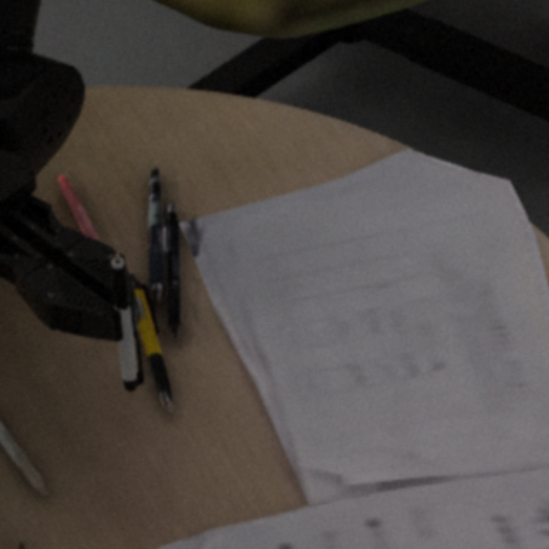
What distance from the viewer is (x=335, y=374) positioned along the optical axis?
2.57 m

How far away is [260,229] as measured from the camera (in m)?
2.68

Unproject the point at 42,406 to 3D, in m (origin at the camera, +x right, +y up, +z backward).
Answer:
(-0.168, -0.095, -2.563)

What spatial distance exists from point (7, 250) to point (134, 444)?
168 millimetres

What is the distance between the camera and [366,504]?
246.9 centimetres

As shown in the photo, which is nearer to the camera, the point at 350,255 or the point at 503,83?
the point at 350,255

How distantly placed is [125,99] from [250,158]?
0.12 metres

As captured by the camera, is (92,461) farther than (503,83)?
No

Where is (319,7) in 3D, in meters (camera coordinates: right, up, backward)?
(0.042, 0.249, -3.320)

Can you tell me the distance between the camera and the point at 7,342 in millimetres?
2611

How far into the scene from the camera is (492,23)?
4007 millimetres

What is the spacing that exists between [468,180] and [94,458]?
39.1cm

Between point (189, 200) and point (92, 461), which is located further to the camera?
point (189, 200)

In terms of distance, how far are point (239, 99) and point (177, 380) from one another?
310mm

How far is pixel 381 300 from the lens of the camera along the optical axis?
103.28 inches

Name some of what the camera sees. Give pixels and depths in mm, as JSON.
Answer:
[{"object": "white pen barrel", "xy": [129, 385], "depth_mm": 2478}, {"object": "black pen", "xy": [174, 300], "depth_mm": 2620}]

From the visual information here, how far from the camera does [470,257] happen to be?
2.65 metres

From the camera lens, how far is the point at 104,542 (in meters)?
2.46
